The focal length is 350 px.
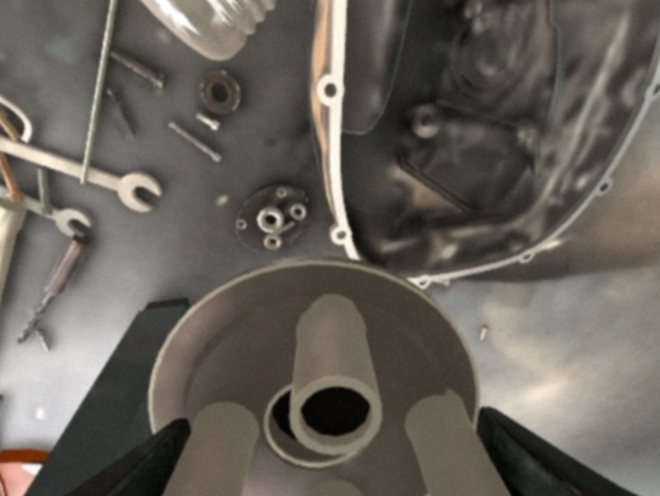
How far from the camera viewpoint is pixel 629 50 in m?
0.23

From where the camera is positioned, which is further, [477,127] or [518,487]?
[477,127]

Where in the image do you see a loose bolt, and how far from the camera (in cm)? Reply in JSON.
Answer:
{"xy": [163, 79], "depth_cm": 25.8}

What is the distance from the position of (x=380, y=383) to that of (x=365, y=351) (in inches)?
1.10

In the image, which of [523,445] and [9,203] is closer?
[523,445]

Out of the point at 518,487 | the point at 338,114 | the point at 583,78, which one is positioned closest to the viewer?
the point at 518,487

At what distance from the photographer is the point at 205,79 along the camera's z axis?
262 millimetres

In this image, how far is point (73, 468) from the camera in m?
0.19

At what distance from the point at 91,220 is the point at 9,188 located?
0.182ft

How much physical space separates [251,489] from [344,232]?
0.528ft

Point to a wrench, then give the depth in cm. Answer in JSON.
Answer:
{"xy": [23, 150], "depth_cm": 27.2}

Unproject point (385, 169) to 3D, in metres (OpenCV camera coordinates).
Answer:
(0.049, -0.067, 0.302)

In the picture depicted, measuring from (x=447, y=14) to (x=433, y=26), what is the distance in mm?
12

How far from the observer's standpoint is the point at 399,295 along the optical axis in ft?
0.29

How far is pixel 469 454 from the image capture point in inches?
2.96

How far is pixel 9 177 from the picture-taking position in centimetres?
27.6

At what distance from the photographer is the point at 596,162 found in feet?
0.86

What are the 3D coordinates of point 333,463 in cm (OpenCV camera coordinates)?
(0.1, 6.3, 9.9)

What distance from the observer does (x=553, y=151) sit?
297mm
